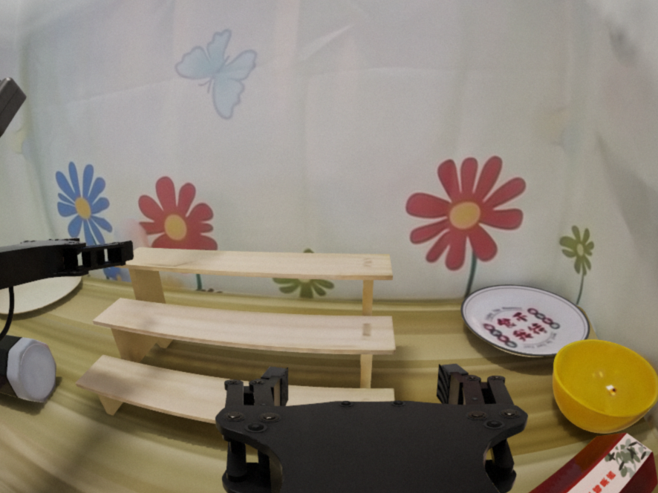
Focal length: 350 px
fingers -> the yellow bowl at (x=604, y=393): lateral, vertical, depth?
A) right: 0.27 m; up: 0.09 m; forward: 0.13 m B) right: 0.27 m; down: 0.09 m; forward: 0.13 m C) left: 0.27 m; up: 0.09 m; forward: 0.13 m D) left: 0.27 m; down: 0.09 m; forward: 0.13 m

B

What vertical offset, in the gripper frame, lies between pixel (x=624, y=442) and the gripper's approach axis?
A) down: 0.08 m B) up: 0.08 m

A

0.47 m forward along the gripper axis — would that still leave it short of the white printed plate at (x=553, y=324)?
A) Yes B) No

B

